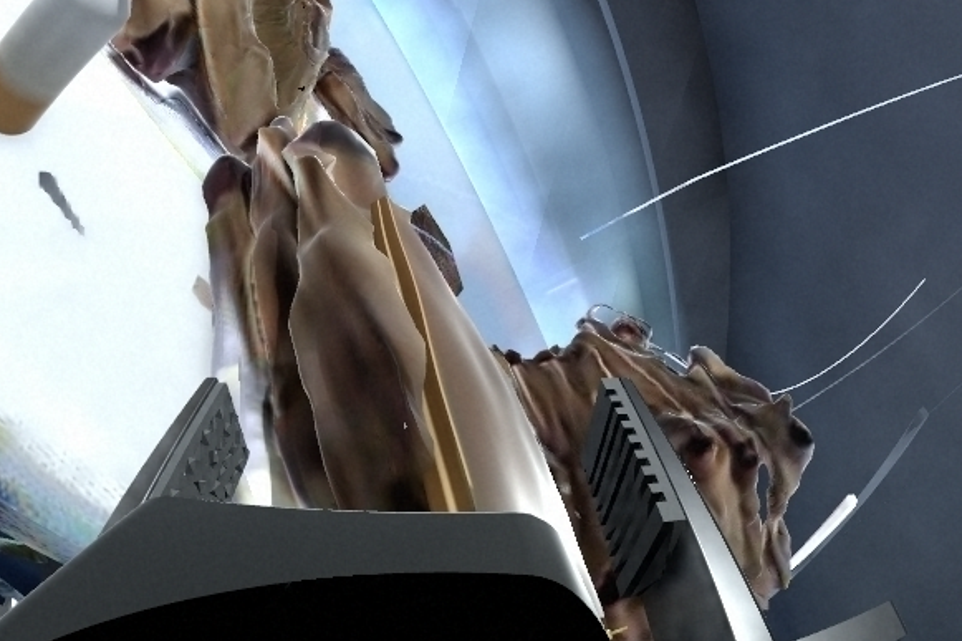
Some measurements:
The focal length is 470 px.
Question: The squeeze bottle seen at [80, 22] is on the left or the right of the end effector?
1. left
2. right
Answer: 1

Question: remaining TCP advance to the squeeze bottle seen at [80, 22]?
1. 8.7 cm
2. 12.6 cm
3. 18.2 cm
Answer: 2

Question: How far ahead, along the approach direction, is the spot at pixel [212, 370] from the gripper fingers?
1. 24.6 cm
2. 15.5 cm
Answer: 2

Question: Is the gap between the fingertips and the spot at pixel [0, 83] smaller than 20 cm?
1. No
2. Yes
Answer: 1

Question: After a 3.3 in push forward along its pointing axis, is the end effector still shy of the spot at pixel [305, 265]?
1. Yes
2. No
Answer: 1

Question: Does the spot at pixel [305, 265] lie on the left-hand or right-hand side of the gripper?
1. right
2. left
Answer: 2

